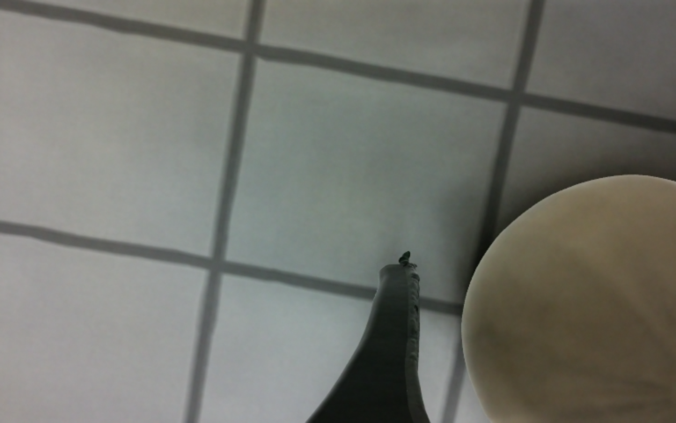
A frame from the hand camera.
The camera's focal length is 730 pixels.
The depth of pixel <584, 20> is 12.7 cm.
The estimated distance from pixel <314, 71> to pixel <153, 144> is 3.2 cm.
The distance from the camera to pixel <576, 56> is 12.7 cm.
